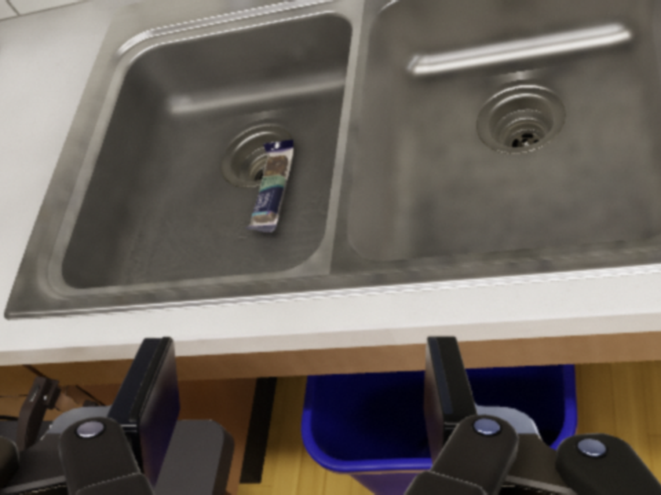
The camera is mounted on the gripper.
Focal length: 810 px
<question>I need to know which is nearer the camera, pixel (x=72, y=127) or pixel (x=219, y=327).</question>
<answer>It looks like pixel (x=219, y=327) is nearer.</answer>
<question>Which is the more distant of pixel (x=266, y=492) and pixel (x=70, y=384)?</question>
<answer>Pixel (x=266, y=492) is further away.</answer>
<question>Pixel (x=203, y=102) vs the granola bar near (x=266, y=223): is the first one farther from the camera?</question>
<answer>Yes.</answer>
<question>what depth is pixel (x=526, y=151) at</question>
<answer>Close to 102.6 centimetres.</answer>
